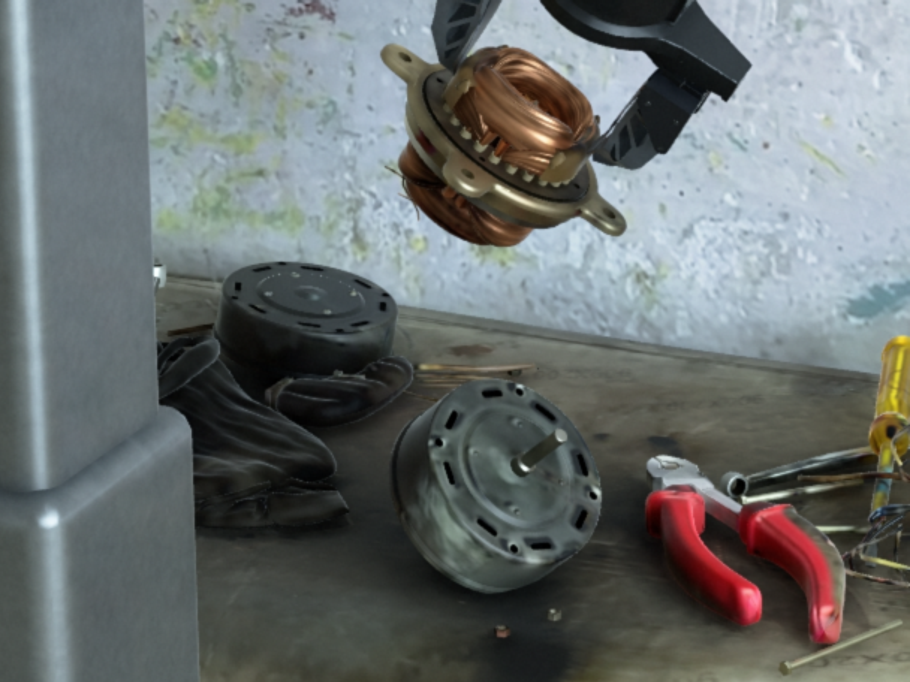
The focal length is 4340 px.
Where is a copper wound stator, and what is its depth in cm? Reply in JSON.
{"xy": [464, 135], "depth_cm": 199.8}
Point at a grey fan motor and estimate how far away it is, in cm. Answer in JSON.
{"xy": [455, 500], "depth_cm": 192.2}
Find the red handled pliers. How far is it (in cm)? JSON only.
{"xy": [823, 576], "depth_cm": 190.3}
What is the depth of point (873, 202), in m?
2.17
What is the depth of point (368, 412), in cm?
213.9
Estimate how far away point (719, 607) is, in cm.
191.2
